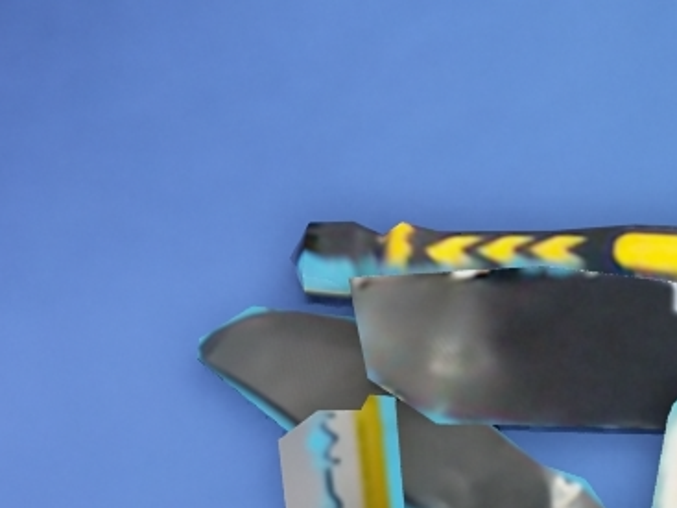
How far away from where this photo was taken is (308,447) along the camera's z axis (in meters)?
0.539

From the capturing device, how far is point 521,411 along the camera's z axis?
539 millimetres

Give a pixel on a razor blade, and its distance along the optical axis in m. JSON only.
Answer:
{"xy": [342, 505], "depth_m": 0.534}

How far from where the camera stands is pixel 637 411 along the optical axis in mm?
536

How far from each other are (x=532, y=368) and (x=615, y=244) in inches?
1.11

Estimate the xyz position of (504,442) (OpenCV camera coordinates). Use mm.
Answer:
(31, 35, 538)

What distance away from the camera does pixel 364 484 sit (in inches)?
21.02

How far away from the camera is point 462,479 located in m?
0.536

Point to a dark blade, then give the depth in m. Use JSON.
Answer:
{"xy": [552, 335], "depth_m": 0.536}

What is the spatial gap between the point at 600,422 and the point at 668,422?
0.050 feet

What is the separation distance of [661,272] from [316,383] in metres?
0.069

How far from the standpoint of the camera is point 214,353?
21.63 inches

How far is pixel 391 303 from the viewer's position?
1.768 feet

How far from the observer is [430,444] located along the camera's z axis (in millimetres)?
539

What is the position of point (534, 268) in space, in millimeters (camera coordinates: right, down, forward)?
(37, 3, 535)

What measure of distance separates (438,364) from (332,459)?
0.027 m
